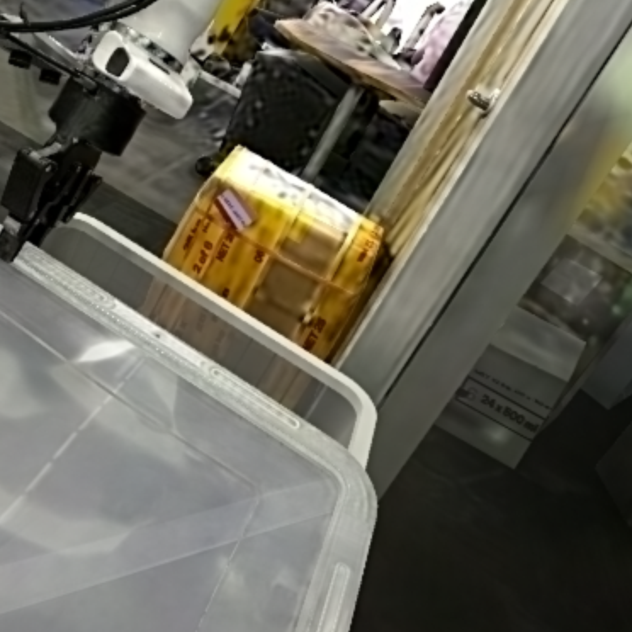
Is pixel [9, 603] further away from the camera than pixel [286, 231]? Write 1 for yes and 0 for no.

0

Please report the distance between the lens and pixel [38, 265].

About 0.599 m.

Find the difference in distance from the camera, pixel [223, 245] versus pixel [140, 529].

About 1.222 m.

Could you estimate how far pixel [253, 230] is from the camera?

About 1.688 m.

Please report the distance between the lens and pixel [36, 619].

About 0.417 m.

From pixel [38, 265], how far is pixel [223, 245]?

About 1.119 m.

Measure the straight-line distance from pixel [9, 603] to pixel [36, 619].

About 0.017 m.

